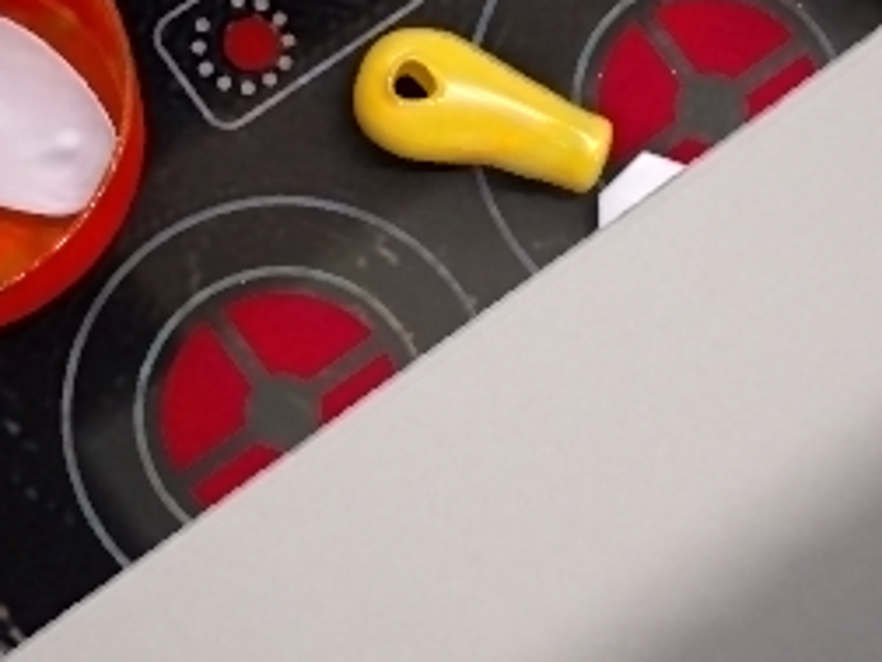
The distance from the camera to the knife at pixel (456, 110) is 44.1 cm.
Width-wise, the knife at pixel (456, 110) comes in at 2.3 cm.
The longest visible dimension of the knife at pixel (456, 110) is 5.5 cm.
The camera's distance to the white spoon at pixel (1, 124) comes out to 44.0 cm.
